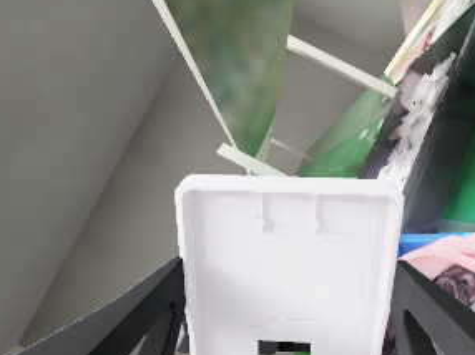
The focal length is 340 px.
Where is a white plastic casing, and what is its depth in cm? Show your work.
Pixel: (268, 271)
Opposite edges: (186, 290), (391, 296)
Size in the image = sqrt((391 - 186)**2 + (296 - 290)**2) = 205 px
Real size ~ 6.8 cm
Distance from the camera = focal length * real size / size in the image = 340 * 6.8 / 205 = 11.3 cm
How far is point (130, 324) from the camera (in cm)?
7.5
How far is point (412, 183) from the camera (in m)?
0.54
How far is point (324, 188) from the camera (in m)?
0.10
